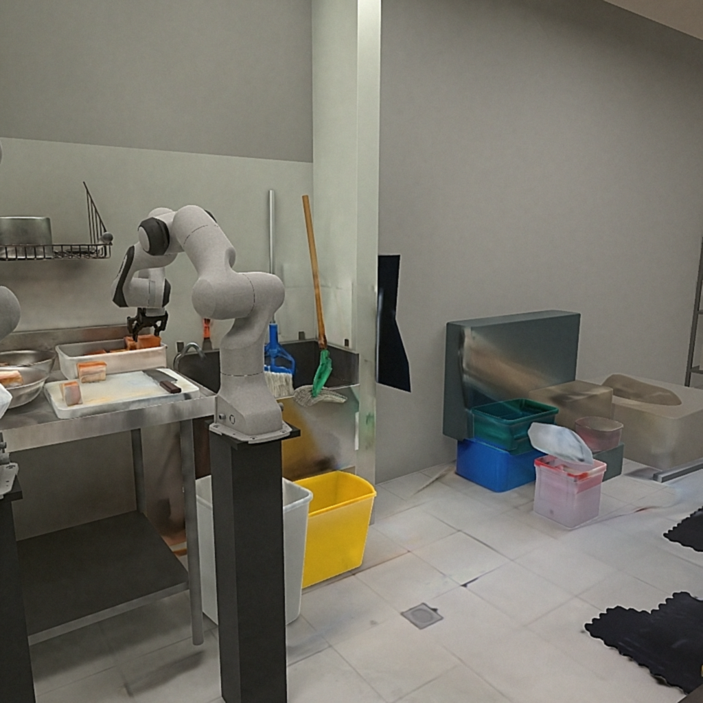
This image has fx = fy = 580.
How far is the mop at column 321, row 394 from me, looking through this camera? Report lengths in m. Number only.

2.3

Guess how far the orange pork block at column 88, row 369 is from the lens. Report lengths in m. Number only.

1.8

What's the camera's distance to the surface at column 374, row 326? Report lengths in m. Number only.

2.5

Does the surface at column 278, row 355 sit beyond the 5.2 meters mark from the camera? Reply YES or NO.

NO

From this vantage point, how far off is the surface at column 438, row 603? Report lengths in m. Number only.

2.1

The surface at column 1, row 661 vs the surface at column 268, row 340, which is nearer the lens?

surface at column 1, row 661

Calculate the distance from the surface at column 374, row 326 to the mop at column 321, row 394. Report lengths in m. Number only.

0.4

